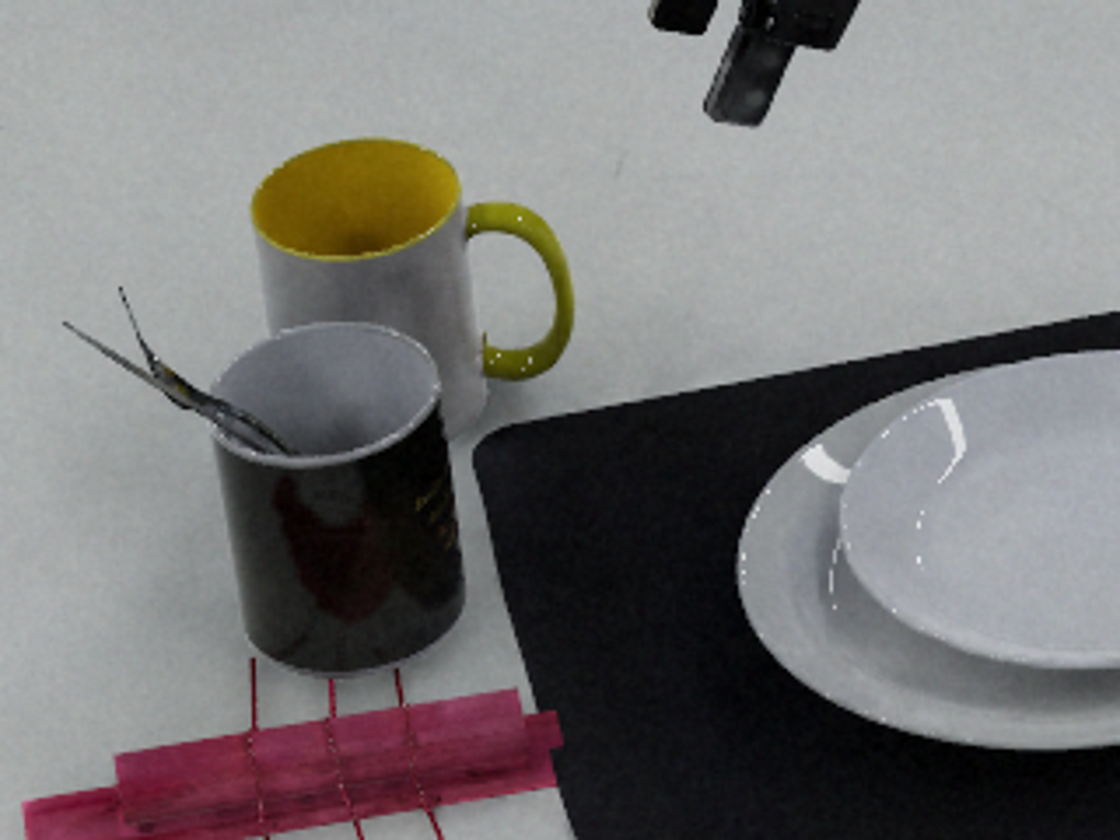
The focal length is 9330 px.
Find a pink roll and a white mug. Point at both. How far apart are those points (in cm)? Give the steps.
Pink roll: at (505, 750), depth ≈ 342.5 cm
White mug: at (372, 236), depth ≈ 362.0 cm
Gap in the image plane ≈ 21.5 cm
Depth gap = 362.0 − 342.5 = 19.5 cm
Straight-line distance = √(gap in the image plane² + depth gap²) = √(21.5² + 19.5²) = 29.0 cm
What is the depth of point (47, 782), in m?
3.48
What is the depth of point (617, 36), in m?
3.79
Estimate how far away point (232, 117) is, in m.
3.79
